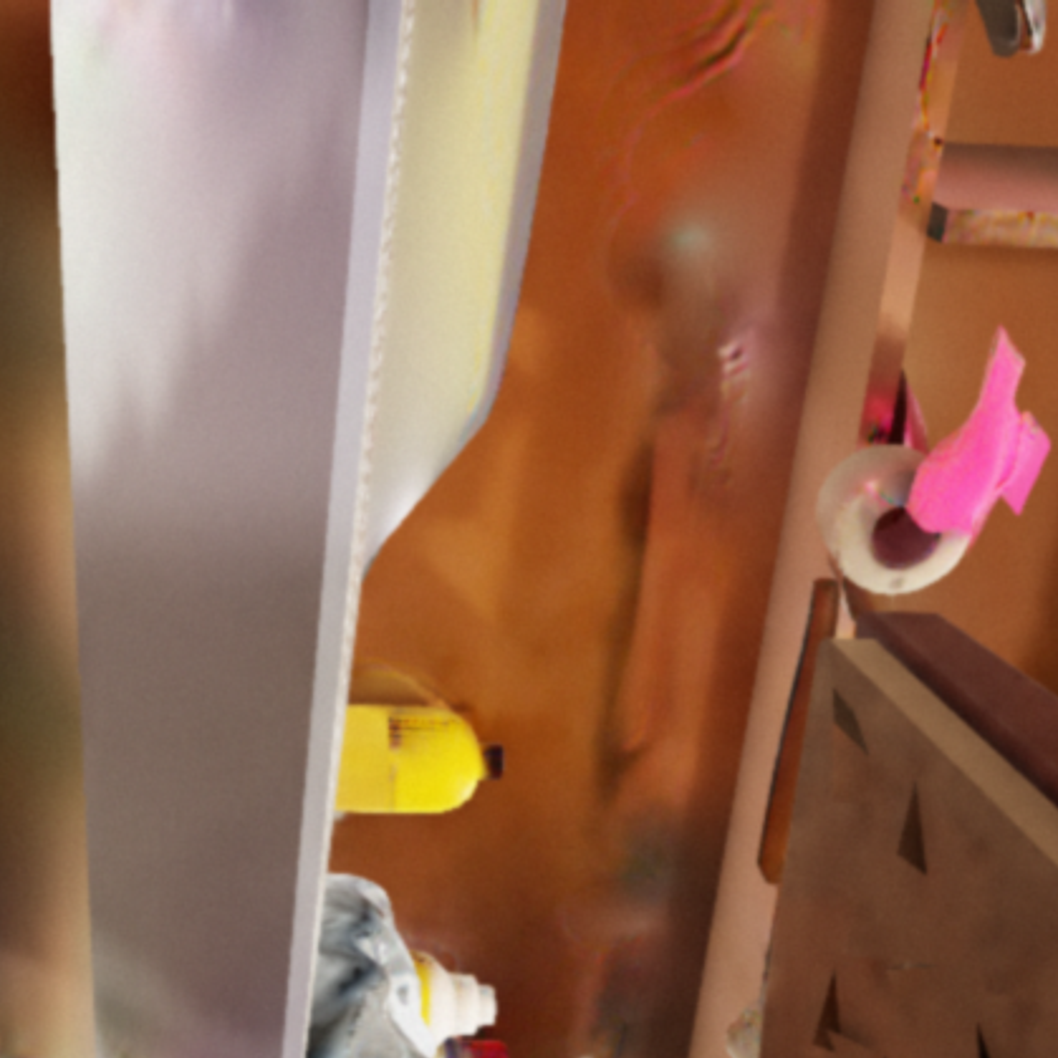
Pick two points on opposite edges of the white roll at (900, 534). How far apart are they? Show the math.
Real size ≈ 7.8 cm
Endpoints: (843, 461), (936, 580)
Size in the image = √((936 − 843)² + (580 − 461)²) = 151 px
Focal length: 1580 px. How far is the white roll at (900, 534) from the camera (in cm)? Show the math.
Depth = focal length × real size ÷ size in the image = 1580 × 7.8 ÷ 151 = 81.6 cm
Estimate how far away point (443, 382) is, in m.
0.217
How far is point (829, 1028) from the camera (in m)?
0.064
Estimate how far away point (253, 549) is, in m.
0.092
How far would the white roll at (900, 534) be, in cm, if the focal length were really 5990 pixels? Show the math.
Depth = focal length × real size ÷ size in the image = 5990 × 7.8 ÷ 151 = 309.4 cm
